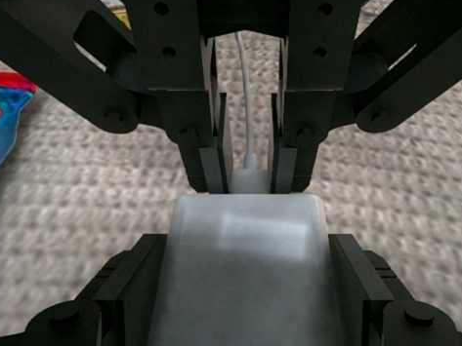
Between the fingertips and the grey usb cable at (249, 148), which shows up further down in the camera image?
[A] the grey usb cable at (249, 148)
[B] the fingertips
[B]

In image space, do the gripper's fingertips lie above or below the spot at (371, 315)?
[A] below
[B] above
[B]

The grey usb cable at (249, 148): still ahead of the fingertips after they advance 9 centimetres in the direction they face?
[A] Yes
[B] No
[B]

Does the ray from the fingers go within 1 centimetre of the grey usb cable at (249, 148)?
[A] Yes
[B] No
[B]

